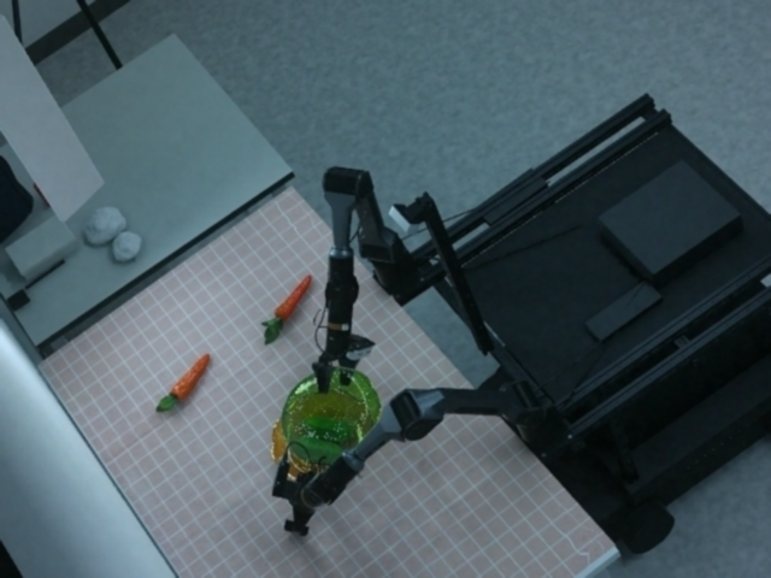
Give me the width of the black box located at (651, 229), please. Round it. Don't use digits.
One foot
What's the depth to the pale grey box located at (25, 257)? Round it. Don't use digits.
Sixteen feet
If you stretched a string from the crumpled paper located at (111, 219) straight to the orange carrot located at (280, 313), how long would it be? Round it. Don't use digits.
Two feet
